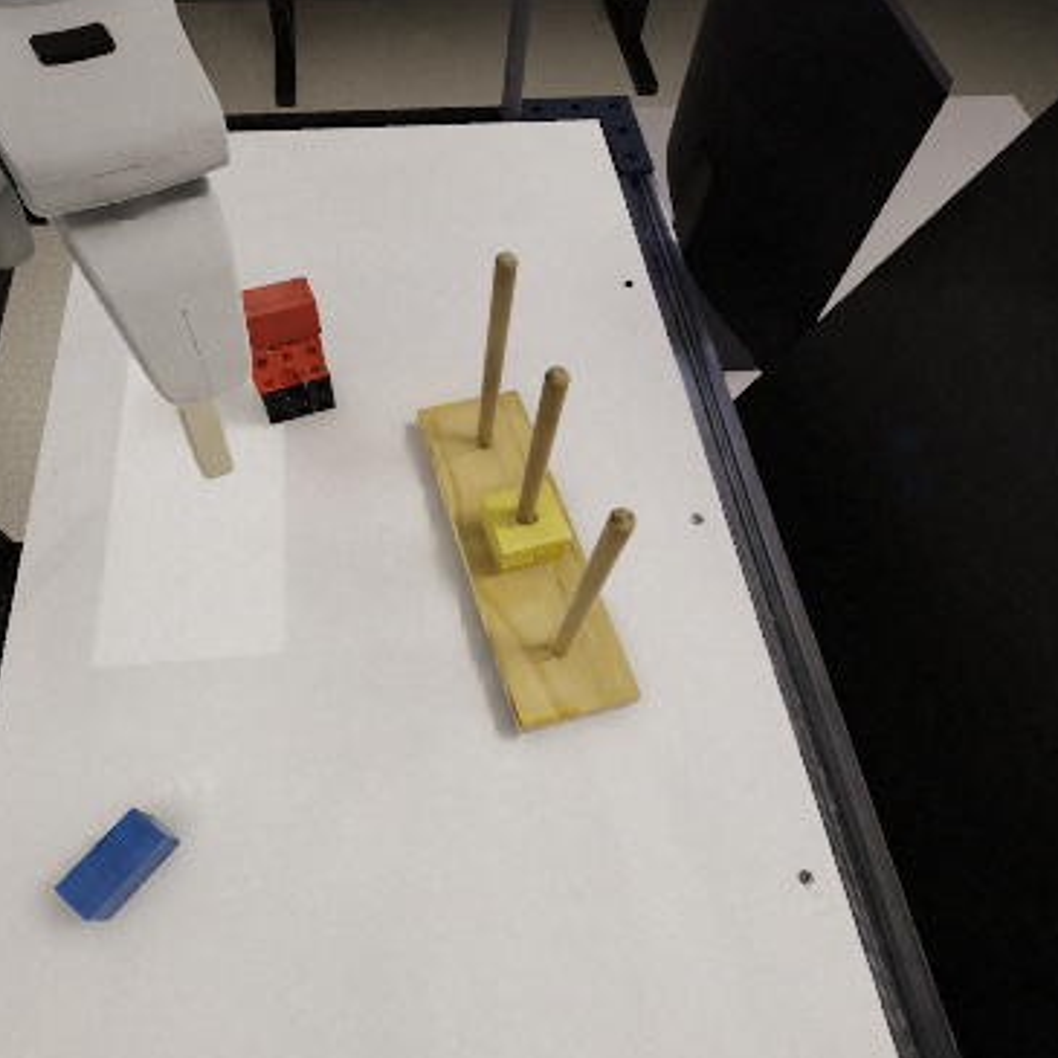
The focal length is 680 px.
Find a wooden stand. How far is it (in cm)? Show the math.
Location: (560, 676)
Edges: (487, 346), (605, 713)
Size in pixels = √((605 - 487)² + (713 - 346)²) = 386 px
Actual size ≈ 25.8 cm
Distance from the camera = focal length · actual size / size in pixels = 680 · 25.8 / 386 = 45.5 cm
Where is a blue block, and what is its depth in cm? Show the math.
Location: (85, 891)
Edges: (96, 843), (139, 886)
Size in pixels = √((139 - 96)² + (886 - 843)²) = 61 px
Actual size ≈ 3.6 cm
Distance from the camera = focal length · actual size / size in pixels = 680 · 3.6 / 61 = 40.1 cm
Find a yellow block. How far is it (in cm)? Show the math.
Location: (505, 529)
Edges: (487, 535), (559, 508)
Size in pixels = √((559 - 487)² + (535 - 508)²) = 77 px
Actual size ≈ 5.4 cm
Distance from the camera = focal length · actual size / size in pixels = 680 · 5.4 / 77 = 47.7 cm
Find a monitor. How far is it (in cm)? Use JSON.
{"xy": [769, 184], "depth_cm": 69.5}
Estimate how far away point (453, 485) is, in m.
0.53
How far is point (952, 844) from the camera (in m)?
0.51
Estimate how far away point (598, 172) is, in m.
0.72
